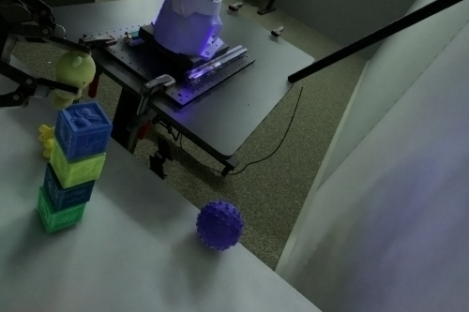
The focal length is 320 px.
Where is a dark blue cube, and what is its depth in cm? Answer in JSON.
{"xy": [81, 193], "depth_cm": 48.2}
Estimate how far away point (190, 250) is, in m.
0.566
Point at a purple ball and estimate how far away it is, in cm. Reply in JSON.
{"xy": [219, 228], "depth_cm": 53.9}
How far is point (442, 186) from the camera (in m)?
0.628
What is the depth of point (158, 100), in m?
0.689
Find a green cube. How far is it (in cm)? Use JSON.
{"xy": [68, 215], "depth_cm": 49.6}
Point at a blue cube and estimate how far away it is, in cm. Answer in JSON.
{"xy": [73, 139], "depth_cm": 39.5}
